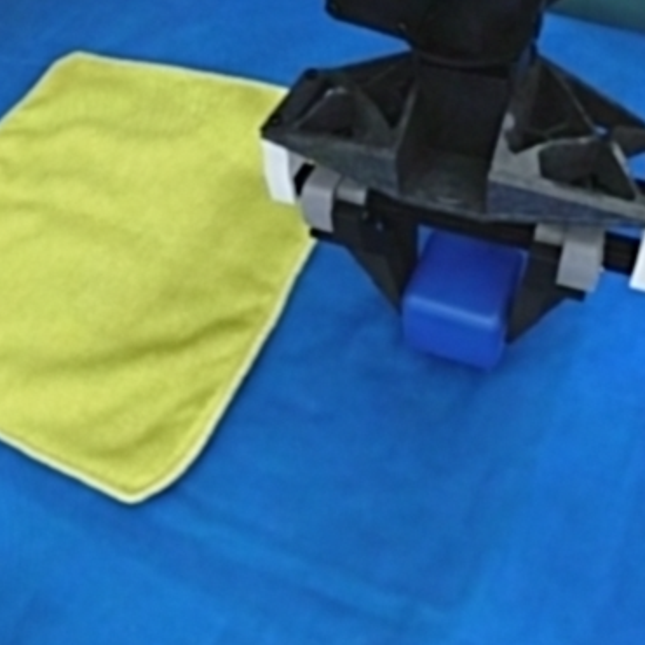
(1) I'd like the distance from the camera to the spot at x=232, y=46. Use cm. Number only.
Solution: 49.7
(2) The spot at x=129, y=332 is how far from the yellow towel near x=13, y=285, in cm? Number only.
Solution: 9.5
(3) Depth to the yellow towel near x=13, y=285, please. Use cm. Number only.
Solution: 38.7
